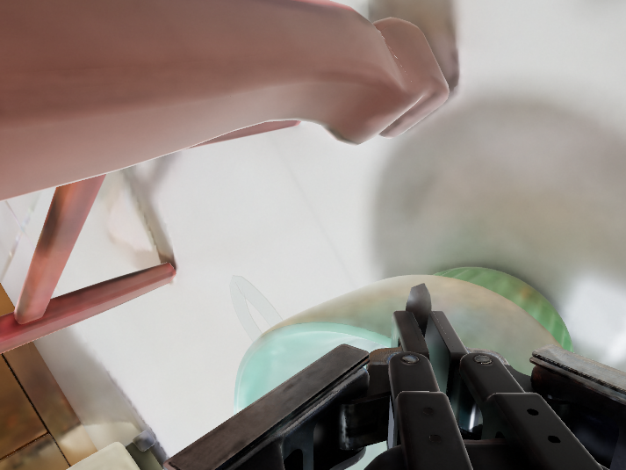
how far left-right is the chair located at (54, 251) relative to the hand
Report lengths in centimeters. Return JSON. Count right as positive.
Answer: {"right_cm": -30.1}
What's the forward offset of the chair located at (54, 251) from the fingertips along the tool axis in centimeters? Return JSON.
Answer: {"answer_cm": 26.0}
